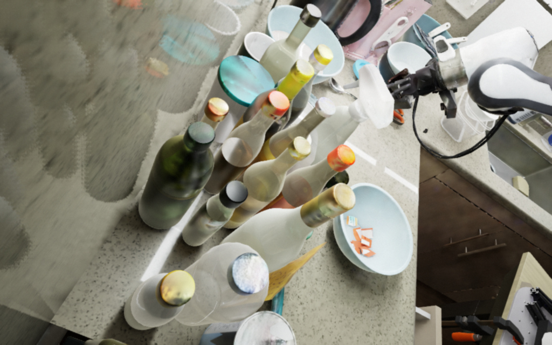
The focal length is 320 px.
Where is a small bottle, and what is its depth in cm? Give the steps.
Location: (216, 206)
Edges: (204, 203), (225, 223)
Apparent size = sqrt((225 - 204)^2 + (223 - 203)^2) = 29 px
True size ≈ 3.8 cm
Depth = focal length * true size / apparent size = 320 * 3.8 / 29 = 41.9 cm
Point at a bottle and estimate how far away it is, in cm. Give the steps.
Location: (226, 160)
Edges: (232, 131), (257, 154)
Apparent size = sqrt((257 - 232)^2 + (154 - 131)^2) = 34 px
True size ≈ 4.9 cm
Depth = focal length * true size / apparent size = 320 * 4.9 / 34 = 46.1 cm
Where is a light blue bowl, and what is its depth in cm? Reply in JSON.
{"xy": [384, 226], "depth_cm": 69.1}
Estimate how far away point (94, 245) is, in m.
0.38
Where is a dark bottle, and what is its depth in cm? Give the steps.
Location: (188, 154)
Edges: (153, 162), (203, 187)
Apparent size = sqrt((203 - 153)^2 + (187 - 162)^2) = 56 px
True size ≈ 6.6 cm
Depth = focal length * true size / apparent size = 320 * 6.6 / 56 = 37.7 cm
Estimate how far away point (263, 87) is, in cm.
53.9
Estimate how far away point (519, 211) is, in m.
1.10
